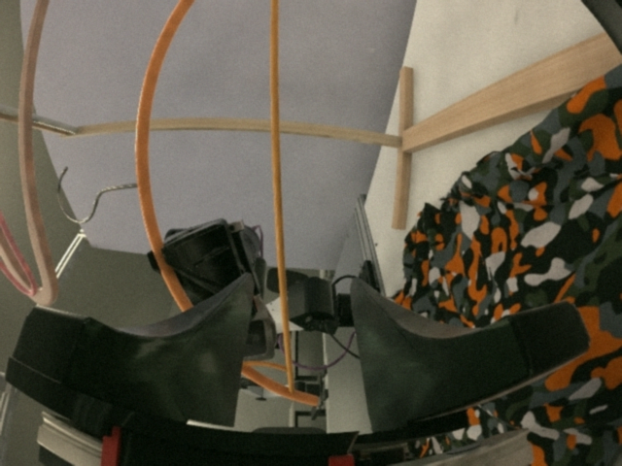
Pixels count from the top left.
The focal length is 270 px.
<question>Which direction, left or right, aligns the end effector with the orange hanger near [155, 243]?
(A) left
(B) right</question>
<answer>(A) left</answer>
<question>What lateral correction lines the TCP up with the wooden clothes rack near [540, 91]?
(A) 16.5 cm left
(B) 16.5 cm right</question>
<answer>(B) 16.5 cm right</answer>
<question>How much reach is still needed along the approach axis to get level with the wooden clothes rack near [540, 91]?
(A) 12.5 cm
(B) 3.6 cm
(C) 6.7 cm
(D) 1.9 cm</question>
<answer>(C) 6.7 cm</answer>
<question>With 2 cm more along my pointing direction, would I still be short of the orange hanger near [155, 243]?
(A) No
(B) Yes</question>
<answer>(B) Yes</answer>
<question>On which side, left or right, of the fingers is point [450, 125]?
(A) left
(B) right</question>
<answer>(B) right</answer>
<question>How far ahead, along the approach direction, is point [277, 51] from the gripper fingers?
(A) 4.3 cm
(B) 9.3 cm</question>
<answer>(B) 9.3 cm</answer>
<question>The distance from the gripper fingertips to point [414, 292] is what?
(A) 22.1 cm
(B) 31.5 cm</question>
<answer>(A) 22.1 cm</answer>
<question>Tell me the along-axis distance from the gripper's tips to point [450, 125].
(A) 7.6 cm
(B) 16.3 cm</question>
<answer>(B) 16.3 cm</answer>
